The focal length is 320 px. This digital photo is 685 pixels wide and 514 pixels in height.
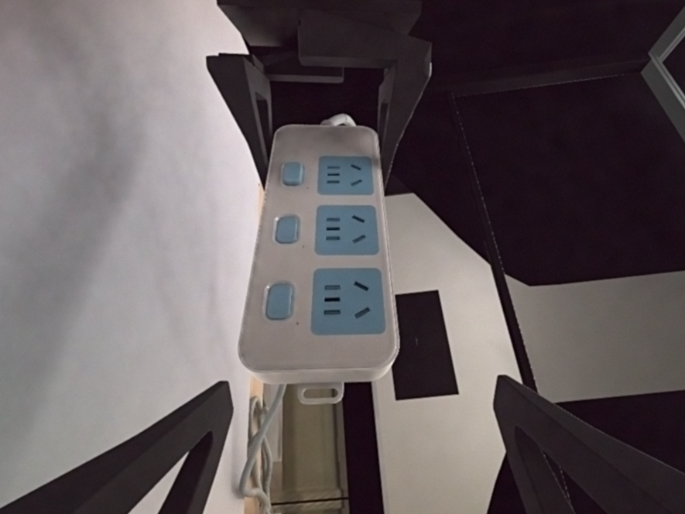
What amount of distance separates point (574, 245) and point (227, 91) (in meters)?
1.402

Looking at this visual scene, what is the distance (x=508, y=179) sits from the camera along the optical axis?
1310 millimetres

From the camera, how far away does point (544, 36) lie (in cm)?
142.4

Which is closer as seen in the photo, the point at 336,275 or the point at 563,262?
the point at 336,275

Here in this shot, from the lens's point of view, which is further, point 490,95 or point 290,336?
point 490,95

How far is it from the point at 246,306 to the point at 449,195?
132.2cm

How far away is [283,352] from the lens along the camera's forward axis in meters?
0.142

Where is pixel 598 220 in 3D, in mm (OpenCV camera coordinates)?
(1023, -146, 1212)

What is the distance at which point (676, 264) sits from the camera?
43.85 inches

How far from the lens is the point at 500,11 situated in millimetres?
1288

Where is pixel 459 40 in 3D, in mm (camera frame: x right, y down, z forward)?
(557, -1026, 1441)

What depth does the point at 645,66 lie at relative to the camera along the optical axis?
4.267 feet

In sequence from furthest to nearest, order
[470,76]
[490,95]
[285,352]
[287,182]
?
[490,95] > [470,76] > [287,182] > [285,352]

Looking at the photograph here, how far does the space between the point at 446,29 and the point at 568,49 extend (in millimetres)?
613

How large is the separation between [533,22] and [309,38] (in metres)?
1.792

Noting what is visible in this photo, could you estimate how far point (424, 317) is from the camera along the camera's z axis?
68.79 inches

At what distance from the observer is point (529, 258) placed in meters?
1.192
